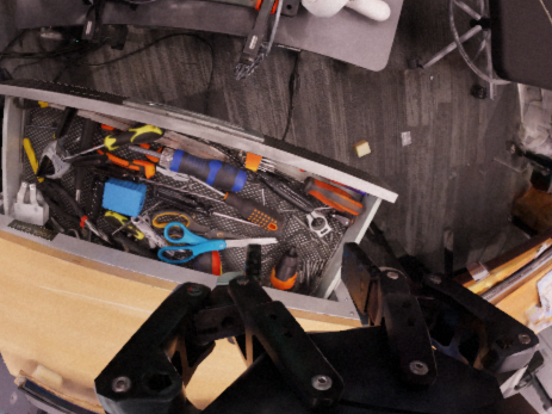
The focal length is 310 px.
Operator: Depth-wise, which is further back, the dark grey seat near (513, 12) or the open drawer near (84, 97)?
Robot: the dark grey seat
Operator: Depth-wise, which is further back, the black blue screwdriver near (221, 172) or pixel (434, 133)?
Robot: pixel (434, 133)
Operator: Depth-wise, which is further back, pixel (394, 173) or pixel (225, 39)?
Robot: pixel (394, 173)
